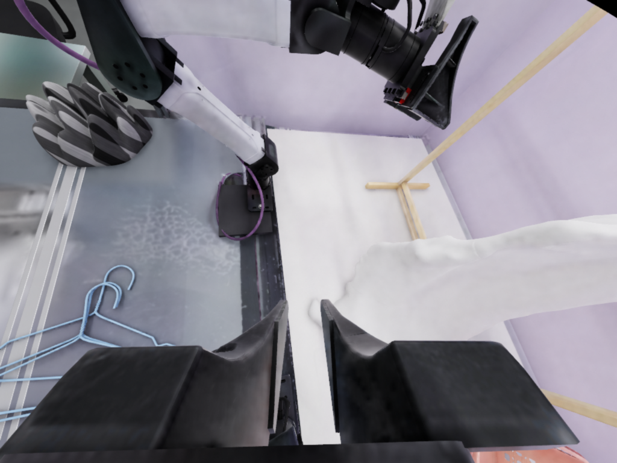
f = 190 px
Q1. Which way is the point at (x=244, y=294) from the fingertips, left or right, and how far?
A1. left by 0.156m

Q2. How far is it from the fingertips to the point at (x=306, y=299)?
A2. 0.401m

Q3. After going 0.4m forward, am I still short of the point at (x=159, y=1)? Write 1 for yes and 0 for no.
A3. 0

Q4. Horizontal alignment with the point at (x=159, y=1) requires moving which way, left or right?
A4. left

